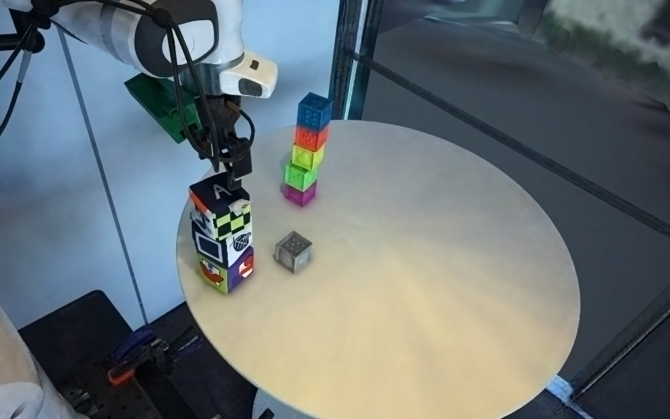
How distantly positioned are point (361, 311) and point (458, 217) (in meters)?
0.392

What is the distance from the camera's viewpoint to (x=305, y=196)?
111.4 centimetres

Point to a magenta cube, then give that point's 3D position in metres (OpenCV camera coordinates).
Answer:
(301, 201), at (-0.078, -0.019, 1.109)

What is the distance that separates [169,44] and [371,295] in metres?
0.667

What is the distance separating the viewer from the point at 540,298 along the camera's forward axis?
3.317 feet

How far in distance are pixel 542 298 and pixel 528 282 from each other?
0.045m

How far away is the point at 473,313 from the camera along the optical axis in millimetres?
961

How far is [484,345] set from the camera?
91.0 centimetres

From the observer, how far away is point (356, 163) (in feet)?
4.154

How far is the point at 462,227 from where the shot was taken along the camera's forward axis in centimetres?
113.9

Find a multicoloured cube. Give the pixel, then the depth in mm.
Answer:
(229, 279), 887 mm

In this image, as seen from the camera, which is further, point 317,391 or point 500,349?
point 500,349

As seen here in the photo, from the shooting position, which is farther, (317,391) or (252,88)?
(317,391)

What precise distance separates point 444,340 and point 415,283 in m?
0.139

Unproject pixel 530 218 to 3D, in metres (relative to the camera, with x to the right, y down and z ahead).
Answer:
(0.500, 0.023, 1.195)

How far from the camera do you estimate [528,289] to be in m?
1.024

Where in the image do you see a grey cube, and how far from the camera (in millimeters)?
[293,251], 955 millimeters

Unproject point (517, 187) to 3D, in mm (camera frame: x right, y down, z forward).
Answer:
(498, -60, 1279)

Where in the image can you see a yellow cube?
(305, 161)

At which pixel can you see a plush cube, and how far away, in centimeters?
(229,208), 76.4 centimeters

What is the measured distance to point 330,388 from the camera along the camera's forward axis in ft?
2.658

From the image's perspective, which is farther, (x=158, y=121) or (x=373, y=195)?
(x=373, y=195)
